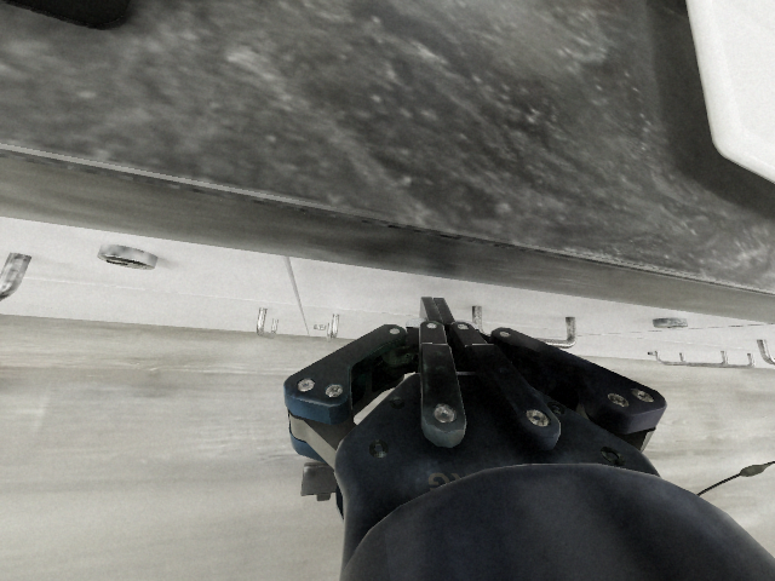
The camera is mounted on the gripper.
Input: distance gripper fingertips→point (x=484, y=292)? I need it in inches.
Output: Looks like 1.5 inches.
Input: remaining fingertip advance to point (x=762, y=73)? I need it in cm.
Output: That'd be 1.8 centimetres.
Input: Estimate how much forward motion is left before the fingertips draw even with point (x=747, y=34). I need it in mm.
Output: Approx. 35 millimetres.
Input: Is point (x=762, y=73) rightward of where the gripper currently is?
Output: Yes.
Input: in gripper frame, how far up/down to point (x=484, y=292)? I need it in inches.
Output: Shift 0.4 inches up.
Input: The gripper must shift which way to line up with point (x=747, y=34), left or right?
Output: Looks like right.
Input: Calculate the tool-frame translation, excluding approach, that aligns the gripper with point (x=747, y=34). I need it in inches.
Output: Shift 6.8 inches right and 6.1 inches up.
